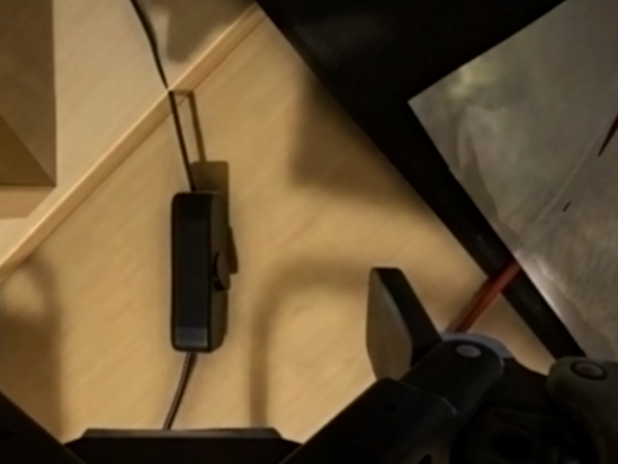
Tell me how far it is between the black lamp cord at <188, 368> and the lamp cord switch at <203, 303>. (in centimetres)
3.0 centimetres
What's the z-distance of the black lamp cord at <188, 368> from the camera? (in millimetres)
298 millimetres
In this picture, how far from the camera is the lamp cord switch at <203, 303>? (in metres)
0.284 metres
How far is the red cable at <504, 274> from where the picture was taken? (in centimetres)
26.0 centimetres
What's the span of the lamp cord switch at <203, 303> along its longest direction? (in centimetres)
5.8 centimetres
